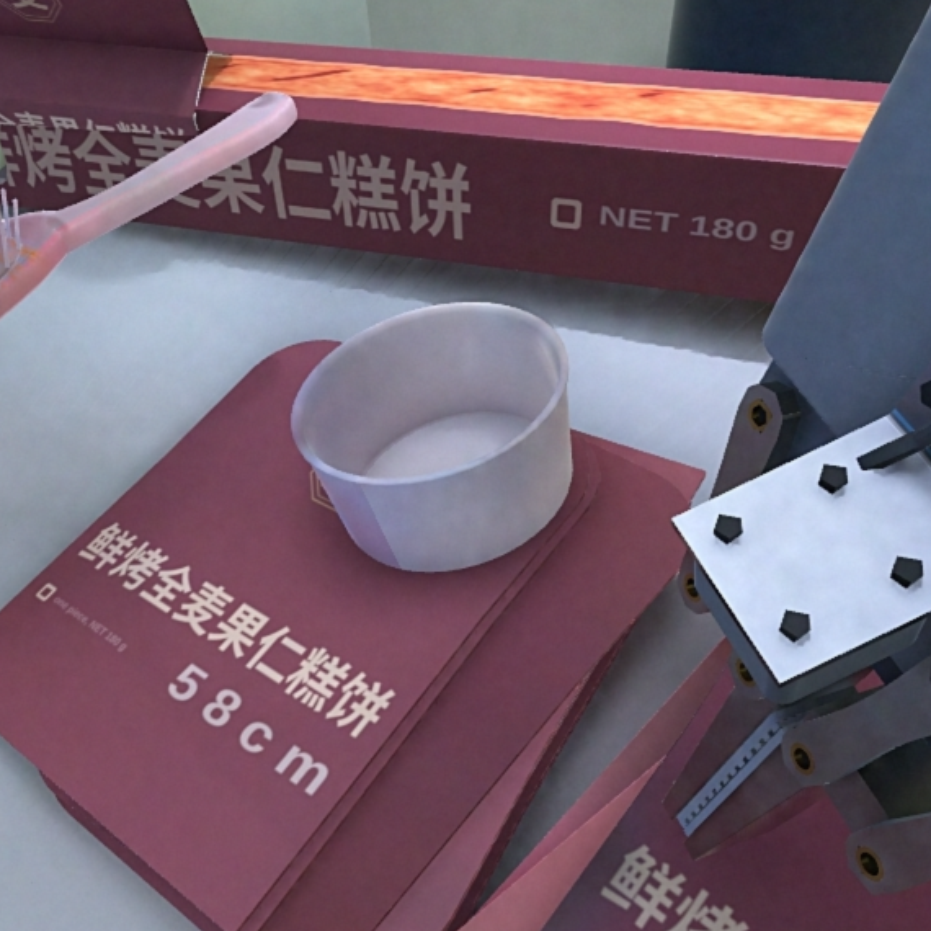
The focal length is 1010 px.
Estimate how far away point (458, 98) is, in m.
0.411
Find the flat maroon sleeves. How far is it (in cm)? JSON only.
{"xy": [271, 685], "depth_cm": 31.9}
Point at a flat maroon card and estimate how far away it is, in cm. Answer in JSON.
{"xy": [621, 572], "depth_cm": 32.4}
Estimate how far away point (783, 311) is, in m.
0.164
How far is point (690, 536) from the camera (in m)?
0.140
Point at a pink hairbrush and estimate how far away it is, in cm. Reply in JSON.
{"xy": [15, 270], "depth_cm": 30.6}
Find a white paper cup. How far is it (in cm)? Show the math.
Position in the image: (449, 482)
Opposite edges: (328, 494), (568, 374)
Size in pixels = sqrt((568 - 328)^2 + (494 - 374)^2) = 268 px
Actual size: about 8.2 cm
Distance = focal length * actual size / size in pixels = 1010 * 8.2 / 268 = 30.9 cm
